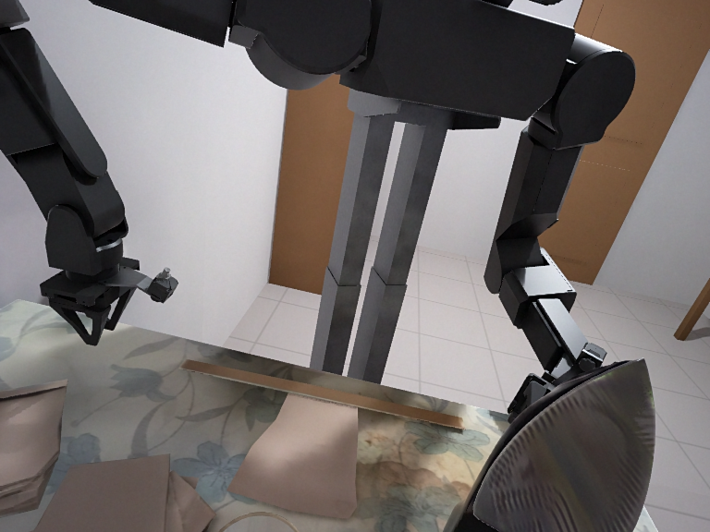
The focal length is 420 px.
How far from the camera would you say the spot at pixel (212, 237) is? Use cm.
153.4
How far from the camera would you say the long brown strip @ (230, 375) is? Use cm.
65.5
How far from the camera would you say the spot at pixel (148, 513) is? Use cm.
44.5
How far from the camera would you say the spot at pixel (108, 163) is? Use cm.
89.1
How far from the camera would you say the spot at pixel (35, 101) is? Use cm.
40.7
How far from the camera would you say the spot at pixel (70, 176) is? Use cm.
44.5
